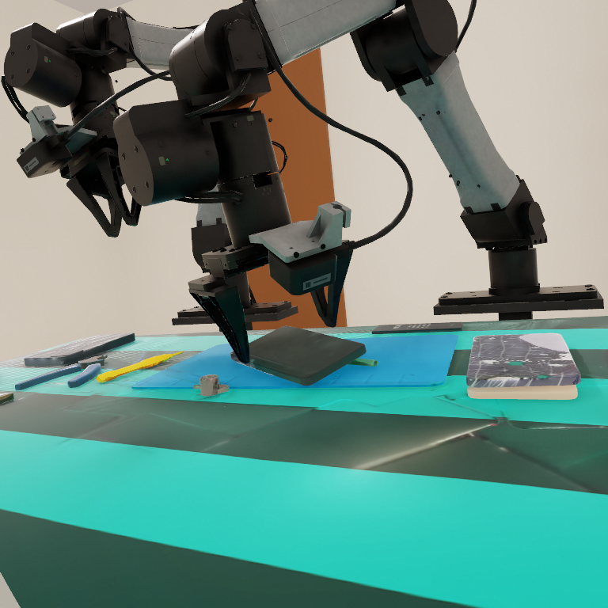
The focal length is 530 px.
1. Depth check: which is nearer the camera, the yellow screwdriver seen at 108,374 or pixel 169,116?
That's pixel 169,116.
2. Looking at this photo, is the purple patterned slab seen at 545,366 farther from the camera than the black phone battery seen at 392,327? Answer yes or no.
no
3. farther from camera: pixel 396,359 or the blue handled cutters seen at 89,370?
The blue handled cutters seen at 89,370 is the more distant one.
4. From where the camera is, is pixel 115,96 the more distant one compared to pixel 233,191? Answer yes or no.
yes
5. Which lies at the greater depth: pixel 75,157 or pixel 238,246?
Farther: pixel 75,157
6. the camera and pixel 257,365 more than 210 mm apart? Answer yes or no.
yes
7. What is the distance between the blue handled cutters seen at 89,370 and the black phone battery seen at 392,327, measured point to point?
About 351 mm apart.
